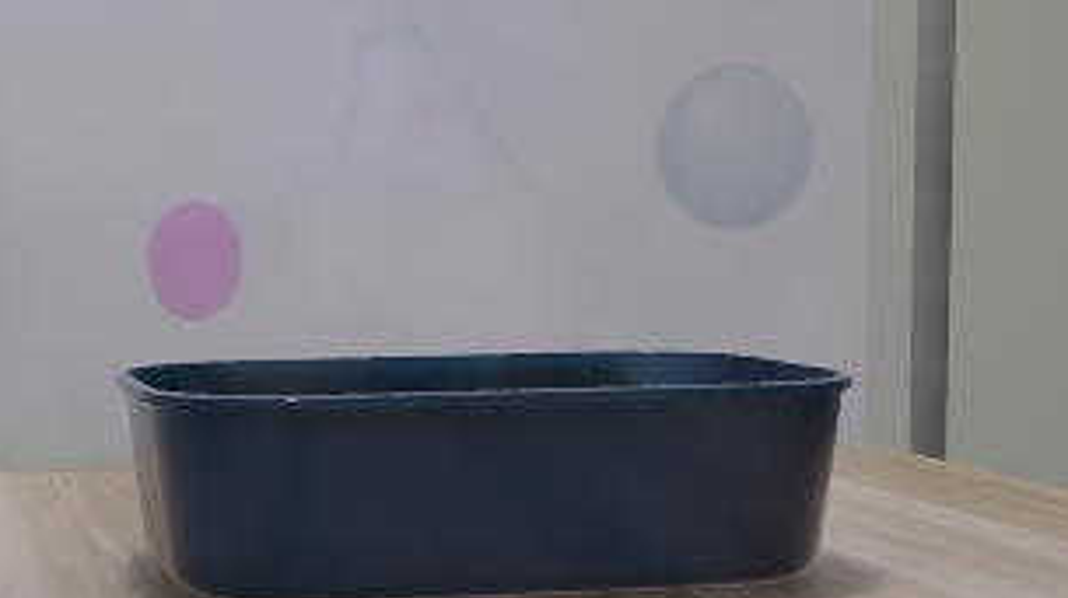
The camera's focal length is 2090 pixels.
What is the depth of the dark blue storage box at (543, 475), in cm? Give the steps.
True size: about 22.5 cm
Edge pixels: (136, 485), (833, 468)
Apparent size = sqrt((833 - 136)^2 + (485 - 468)^2) = 697 px
Distance from the camera = focal length * true size / apparent size = 2090 * 22.5 / 697 = 67.5 cm
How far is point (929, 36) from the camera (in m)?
1.126
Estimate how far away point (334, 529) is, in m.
0.644
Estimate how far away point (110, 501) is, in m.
0.900
